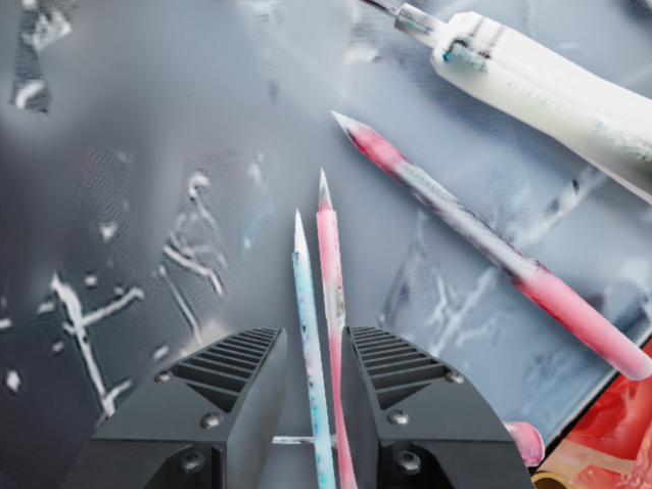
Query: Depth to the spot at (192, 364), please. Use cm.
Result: 8.7 cm.
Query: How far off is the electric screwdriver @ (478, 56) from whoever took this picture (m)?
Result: I'd say 0.132 m.
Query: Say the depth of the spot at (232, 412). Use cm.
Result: Its depth is about 6.5 cm.
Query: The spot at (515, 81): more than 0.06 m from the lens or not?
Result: Yes.
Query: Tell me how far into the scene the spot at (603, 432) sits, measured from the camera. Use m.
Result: It's roughly 0.623 m from the lens.
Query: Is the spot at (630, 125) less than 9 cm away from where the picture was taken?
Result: No.
